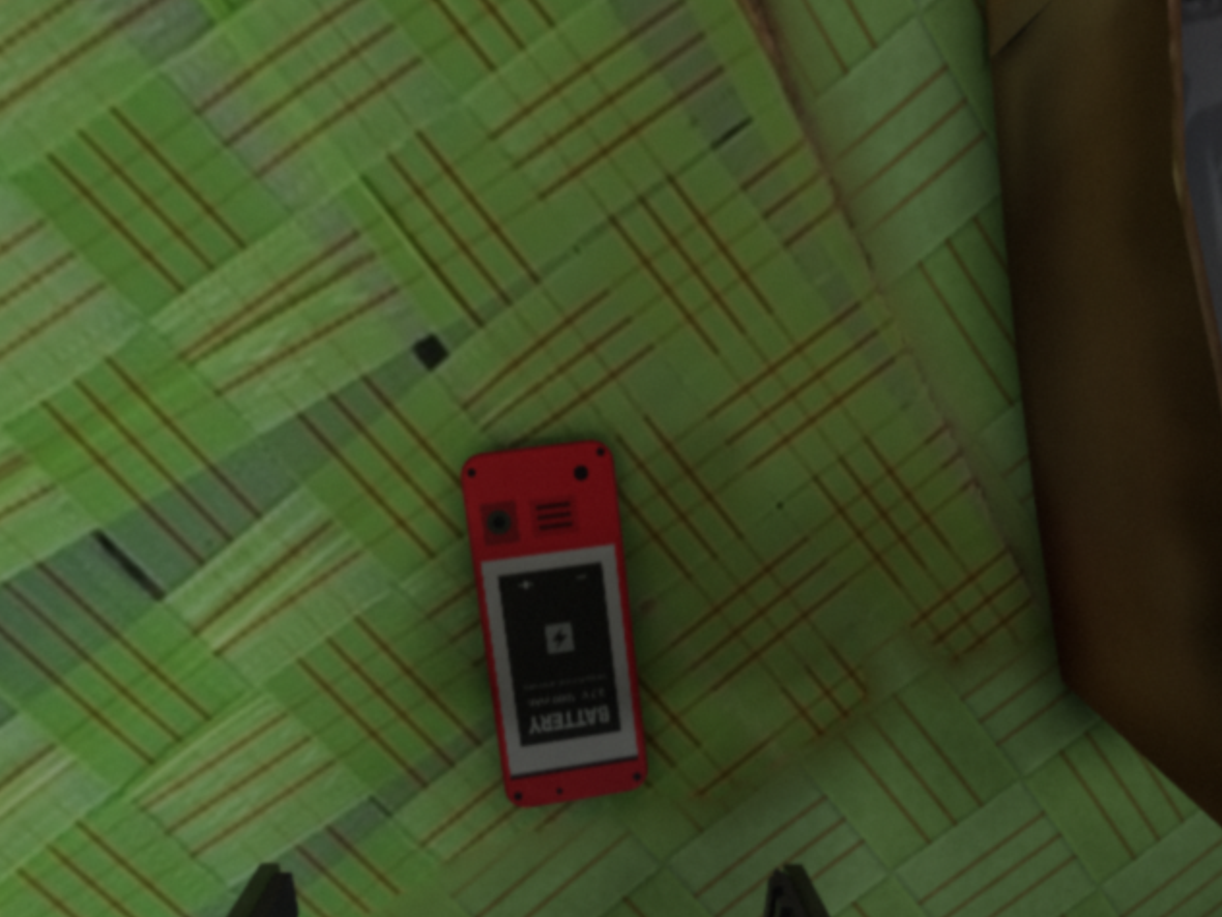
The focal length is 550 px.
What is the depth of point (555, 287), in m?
0.17
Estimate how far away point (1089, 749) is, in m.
0.20
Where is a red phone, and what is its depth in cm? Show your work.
Pixel: (523, 581)
Edges: (533, 446), (583, 798)
Apparent span = √((583 − 533)² + (798 − 446)²) = 356 px
True span ≈ 11.1 cm
Depth = focal length × true span ÷ apparent span = 550 × 11.1 ÷ 356 = 17.1 cm
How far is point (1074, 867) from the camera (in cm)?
20.5
